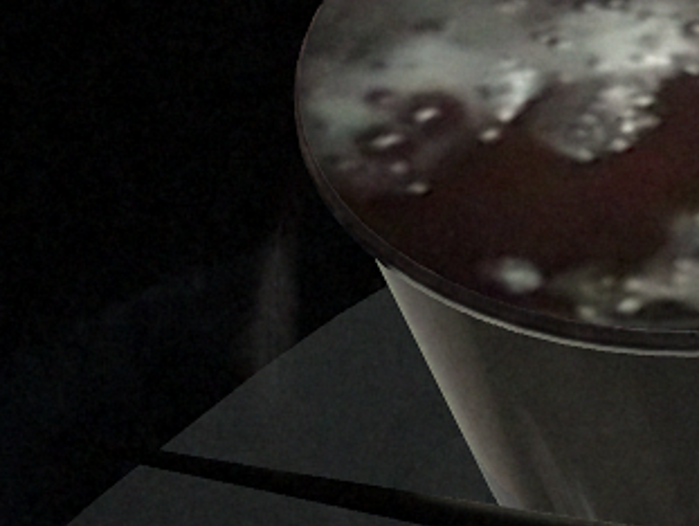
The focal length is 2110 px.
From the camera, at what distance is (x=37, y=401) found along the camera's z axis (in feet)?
1.131

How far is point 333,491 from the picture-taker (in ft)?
1.018

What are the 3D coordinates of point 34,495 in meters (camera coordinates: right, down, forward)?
(-0.051, 0.038, 0.346)

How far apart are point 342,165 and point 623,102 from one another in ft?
0.145

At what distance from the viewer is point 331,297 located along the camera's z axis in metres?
0.391

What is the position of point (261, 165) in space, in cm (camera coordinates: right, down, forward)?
(-1.5, -1.7, 37.2)

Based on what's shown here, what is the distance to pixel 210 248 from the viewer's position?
0.367 m

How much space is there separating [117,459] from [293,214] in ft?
0.203

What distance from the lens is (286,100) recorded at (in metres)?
0.372

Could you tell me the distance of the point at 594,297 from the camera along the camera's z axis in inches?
11.53

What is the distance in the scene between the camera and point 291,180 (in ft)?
1.240

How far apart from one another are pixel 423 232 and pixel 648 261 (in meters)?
0.033

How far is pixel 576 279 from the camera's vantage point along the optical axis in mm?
296

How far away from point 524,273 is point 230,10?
0.085 metres

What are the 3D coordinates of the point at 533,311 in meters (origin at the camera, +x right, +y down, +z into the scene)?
(0.026, 0.007, 0.292)

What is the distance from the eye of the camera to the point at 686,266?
29.5 cm
